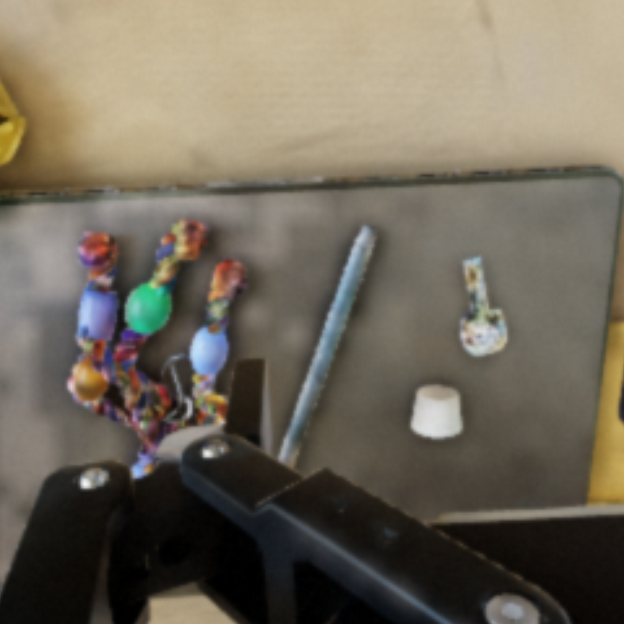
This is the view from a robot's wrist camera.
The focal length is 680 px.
The patterned key near (482, 339) has a depth from the camera of 35.5 cm.
Along the camera's viewing axis, the point at (318, 198) is 33.1 cm out.
Of the pen near (339, 323) and the point at (159, 552), the lower depth value goes to the point at (159, 552).
The distance from the point at (318, 529) to the patterned key near (482, 339) is 28.3 cm.
Looking at the point at (334, 84) and the point at (555, 578), what sits nearer the lens is the point at (555, 578).
